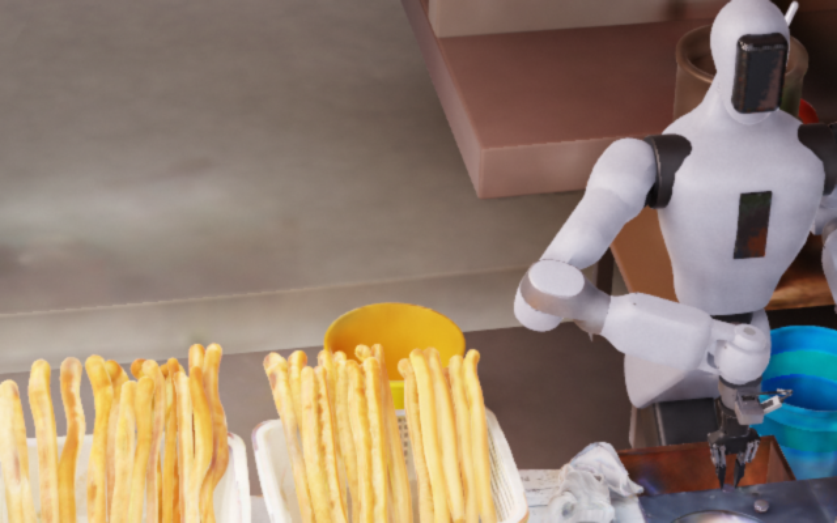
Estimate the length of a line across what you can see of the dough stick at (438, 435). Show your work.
Real span ≈ 6.1 cm
Edge pixels: (422, 438), (457, 433)
Span in pixels = √((457 - 422)² + (438 - 433)²) = 35 px
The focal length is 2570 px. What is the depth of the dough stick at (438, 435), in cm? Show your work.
Distance = focal length × real span / span in pixels = 2570 × 6.1 / 35 = 447.9 cm
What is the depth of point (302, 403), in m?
4.416
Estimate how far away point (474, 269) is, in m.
6.225
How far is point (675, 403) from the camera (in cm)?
519.7
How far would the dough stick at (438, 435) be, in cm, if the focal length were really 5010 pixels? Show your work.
Distance = focal length × real span / span in pixels = 5010 × 6.1 / 35 = 873.2 cm
